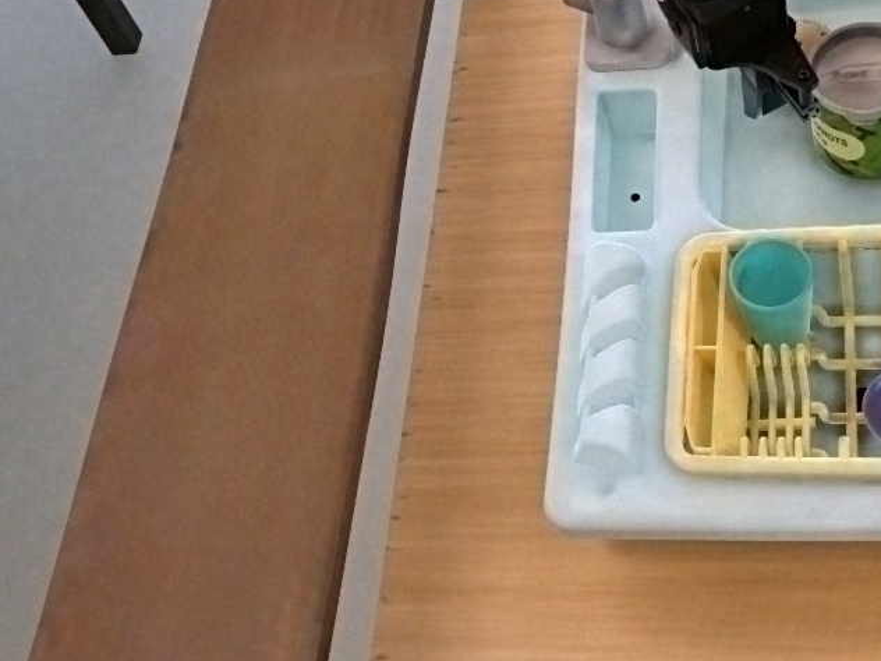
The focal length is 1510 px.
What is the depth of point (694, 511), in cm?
68.7
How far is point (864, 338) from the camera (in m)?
0.780
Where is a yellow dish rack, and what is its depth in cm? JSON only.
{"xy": [722, 438], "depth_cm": 70.7}
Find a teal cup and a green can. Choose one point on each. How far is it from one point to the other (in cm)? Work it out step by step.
Teal cup: pixel (757, 267), depth ≈ 75.1 cm
Green can: pixel (845, 155), depth ≈ 82.7 cm
Difference across the image ≈ 8.2 cm
Depth difference = 82.7 − 75.1 = 7.6 cm
Distance = √(difference across the image² + depth difference²) = √(8.2² + 7.6²) = 11.2 cm
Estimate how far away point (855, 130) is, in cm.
80.5
